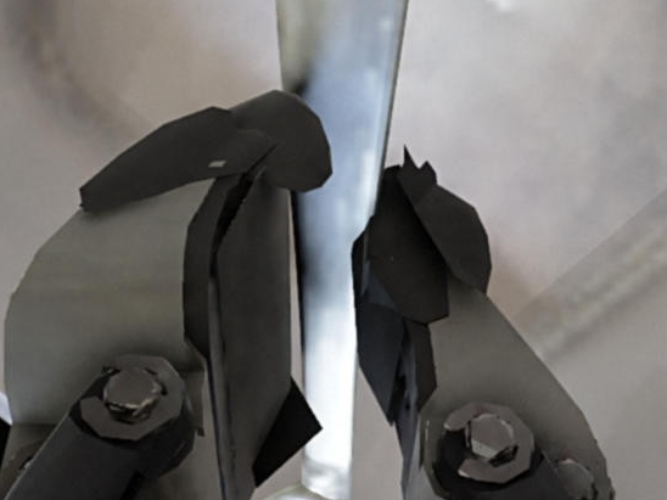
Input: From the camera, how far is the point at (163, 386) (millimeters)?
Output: 78
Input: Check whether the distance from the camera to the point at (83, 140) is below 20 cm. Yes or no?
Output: no
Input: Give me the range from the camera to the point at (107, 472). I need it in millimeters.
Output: 71
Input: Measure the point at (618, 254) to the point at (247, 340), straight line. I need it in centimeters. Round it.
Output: 19
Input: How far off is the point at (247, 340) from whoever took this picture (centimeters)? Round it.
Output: 10
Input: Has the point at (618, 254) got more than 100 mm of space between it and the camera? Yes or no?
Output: yes
